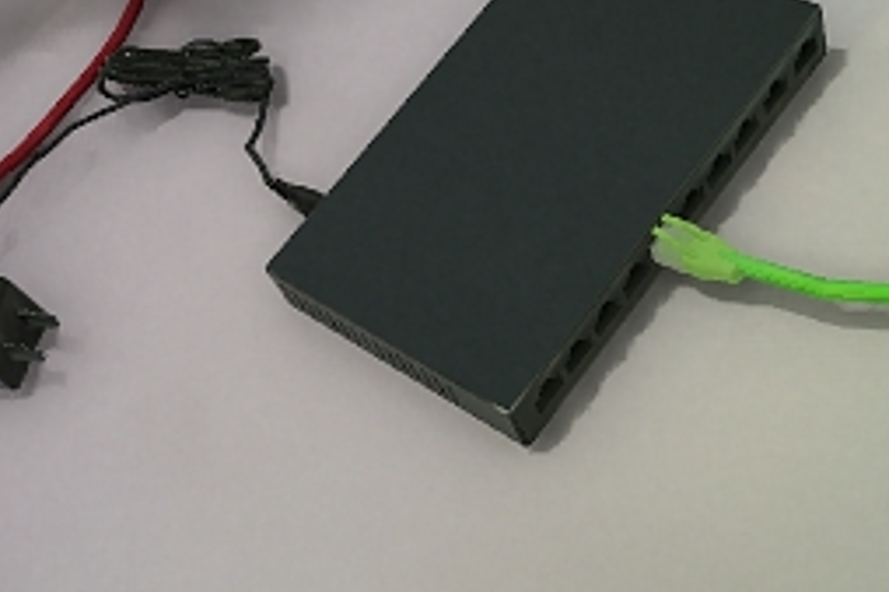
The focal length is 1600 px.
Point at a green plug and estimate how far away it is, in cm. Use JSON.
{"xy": [687, 253], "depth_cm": 45.1}
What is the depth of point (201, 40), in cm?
58.2
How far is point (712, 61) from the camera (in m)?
0.481
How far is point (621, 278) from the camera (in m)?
0.453
